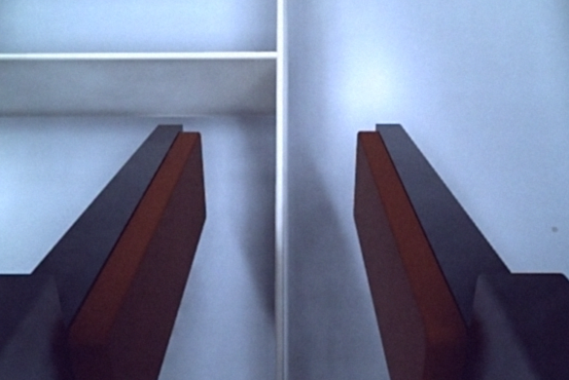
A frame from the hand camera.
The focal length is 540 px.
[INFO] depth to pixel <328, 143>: 11.3 cm
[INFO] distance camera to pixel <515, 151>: 11.2 cm
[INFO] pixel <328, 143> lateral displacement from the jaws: right: 1.0 cm
